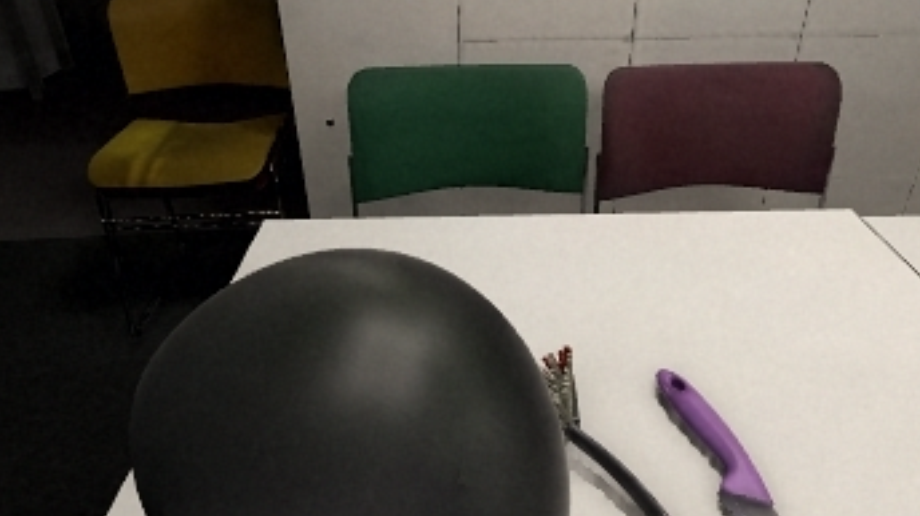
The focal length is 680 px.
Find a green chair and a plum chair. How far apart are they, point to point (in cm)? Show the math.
Green chair: at (512, 110), depth ≈ 135.4 cm
Plum chair: at (798, 110), depth ≈ 133.2 cm
Offset across the image ≈ 56.2 cm
Depth offset = 135.4 − 133.2 = 2.2 cm
Straight-line distance = √(offset across the image² + depth offset²) = √(56.2² + 2.2²) = 56.2 cm
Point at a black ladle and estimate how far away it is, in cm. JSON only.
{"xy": [397, 493], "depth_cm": 9.4}
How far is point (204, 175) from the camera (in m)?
1.57
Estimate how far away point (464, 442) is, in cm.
10.2
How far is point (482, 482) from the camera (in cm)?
10.2
